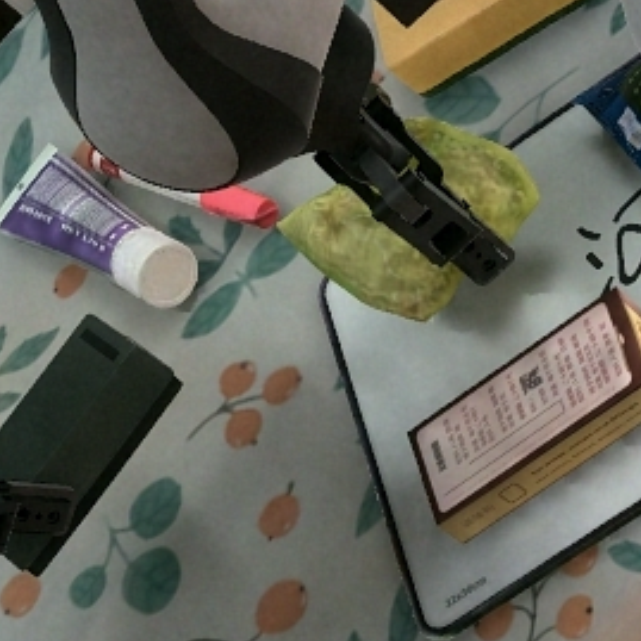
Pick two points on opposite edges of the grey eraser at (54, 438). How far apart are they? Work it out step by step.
True size ≈ 5.7 cm
Endpoints: (14, 407), (111, 481)
Apparent size = √((111 − 14)² + (481 − 407)²) = 122 px
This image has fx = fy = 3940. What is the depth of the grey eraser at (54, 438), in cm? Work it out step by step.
Depth = focal length × true size ÷ apparent size = 3940 × 5.7 ÷ 122 = 184.1 cm
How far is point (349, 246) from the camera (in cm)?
175.0
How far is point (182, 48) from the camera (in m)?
1.430
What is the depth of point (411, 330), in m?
1.788
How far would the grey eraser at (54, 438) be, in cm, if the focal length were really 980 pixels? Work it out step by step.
Depth = focal length × true size ÷ apparent size = 980 × 5.7 ÷ 122 = 45.8 cm
